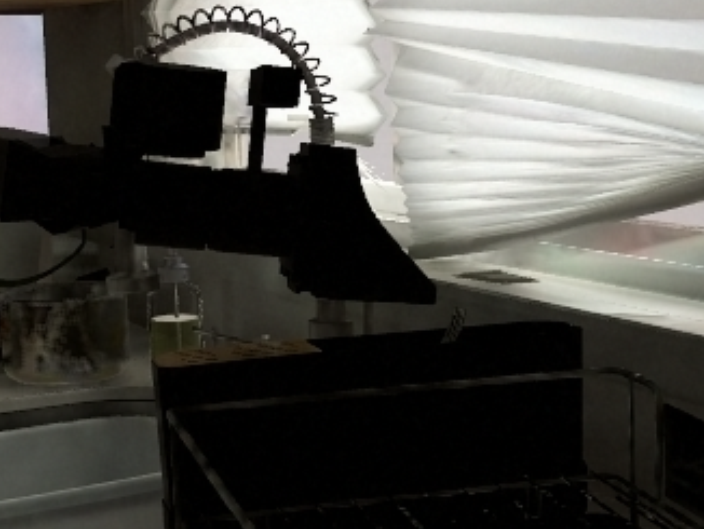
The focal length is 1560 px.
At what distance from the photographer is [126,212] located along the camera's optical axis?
3.406ft

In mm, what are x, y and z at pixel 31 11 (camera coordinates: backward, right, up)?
(-2708, -555, 437)

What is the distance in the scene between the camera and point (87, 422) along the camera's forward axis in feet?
6.226

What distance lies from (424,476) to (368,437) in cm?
5.0

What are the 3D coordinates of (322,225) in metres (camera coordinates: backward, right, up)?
(-1.023, -0.019, 0.025)

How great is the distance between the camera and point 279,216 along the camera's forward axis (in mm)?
1029

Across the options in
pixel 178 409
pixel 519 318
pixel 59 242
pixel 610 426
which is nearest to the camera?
pixel 178 409

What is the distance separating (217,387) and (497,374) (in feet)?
0.646

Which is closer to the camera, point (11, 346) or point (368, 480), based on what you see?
point (368, 480)

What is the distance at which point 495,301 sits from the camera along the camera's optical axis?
1.509m

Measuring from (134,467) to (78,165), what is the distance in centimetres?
93.3

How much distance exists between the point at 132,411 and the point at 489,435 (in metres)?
0.930

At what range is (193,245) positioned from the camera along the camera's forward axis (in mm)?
1035

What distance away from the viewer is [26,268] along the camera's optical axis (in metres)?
2.605

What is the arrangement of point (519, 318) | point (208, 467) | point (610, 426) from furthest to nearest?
1. point (519, 318)
2. point (610, 426)
3. point (208, 467)

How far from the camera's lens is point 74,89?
102.81 inches

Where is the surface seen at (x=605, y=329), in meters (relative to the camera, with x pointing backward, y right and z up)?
(-1.357, 0.221, -0.056)

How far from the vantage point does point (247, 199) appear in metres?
1.027

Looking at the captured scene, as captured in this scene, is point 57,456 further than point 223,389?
Yes

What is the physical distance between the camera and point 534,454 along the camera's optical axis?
1089mm

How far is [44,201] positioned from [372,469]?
284mm

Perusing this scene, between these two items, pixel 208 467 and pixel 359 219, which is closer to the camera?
pixel 208 467

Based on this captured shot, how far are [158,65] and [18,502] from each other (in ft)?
2.222
